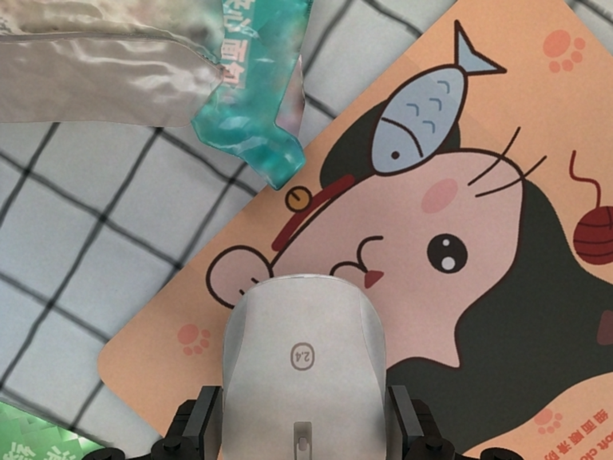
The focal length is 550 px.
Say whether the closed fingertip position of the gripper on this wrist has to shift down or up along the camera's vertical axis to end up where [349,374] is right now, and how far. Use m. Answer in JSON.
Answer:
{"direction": "up", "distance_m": 0.020}

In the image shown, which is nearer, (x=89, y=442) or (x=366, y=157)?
(x=366, y=157)

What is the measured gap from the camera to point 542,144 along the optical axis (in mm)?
235

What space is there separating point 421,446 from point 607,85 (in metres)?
0.170

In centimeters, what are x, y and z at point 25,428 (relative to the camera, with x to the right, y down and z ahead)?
(-13.1, 9.3, 25.7)

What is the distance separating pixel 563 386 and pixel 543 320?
0.034 meters

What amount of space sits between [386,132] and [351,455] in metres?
0.128

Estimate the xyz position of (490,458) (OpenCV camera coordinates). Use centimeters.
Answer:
(5.2, 6.4, 15.5)

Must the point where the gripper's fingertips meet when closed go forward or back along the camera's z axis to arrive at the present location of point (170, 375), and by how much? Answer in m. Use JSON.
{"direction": "forward", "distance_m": 0.047}

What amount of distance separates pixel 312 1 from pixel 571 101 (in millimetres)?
117

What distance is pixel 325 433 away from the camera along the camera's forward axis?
0.183m

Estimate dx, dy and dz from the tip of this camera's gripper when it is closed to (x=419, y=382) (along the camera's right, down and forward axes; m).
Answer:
(0.053, 0.003, 0.048)

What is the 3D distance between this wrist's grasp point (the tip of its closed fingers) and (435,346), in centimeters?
7.6

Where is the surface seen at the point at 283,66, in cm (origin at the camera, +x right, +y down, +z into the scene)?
(-0.9, -6.3, 21.3)

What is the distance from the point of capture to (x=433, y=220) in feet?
0.789

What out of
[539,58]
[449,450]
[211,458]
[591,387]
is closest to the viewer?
[449,450]

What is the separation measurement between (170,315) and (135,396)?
0.043 metres

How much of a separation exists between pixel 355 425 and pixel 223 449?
0.160 ft

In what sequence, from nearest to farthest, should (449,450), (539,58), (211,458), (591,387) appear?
(449,450)
(211,458)
(539,58)
(591,387)

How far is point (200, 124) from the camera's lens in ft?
0.719

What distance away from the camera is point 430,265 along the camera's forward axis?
244 millimetres

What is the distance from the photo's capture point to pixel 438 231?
241mm

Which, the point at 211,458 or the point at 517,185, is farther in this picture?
the point at 517,185

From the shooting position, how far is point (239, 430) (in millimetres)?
189

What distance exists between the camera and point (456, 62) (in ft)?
0.752

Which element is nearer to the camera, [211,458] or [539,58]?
[211,458]

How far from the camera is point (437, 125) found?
9.20 inches
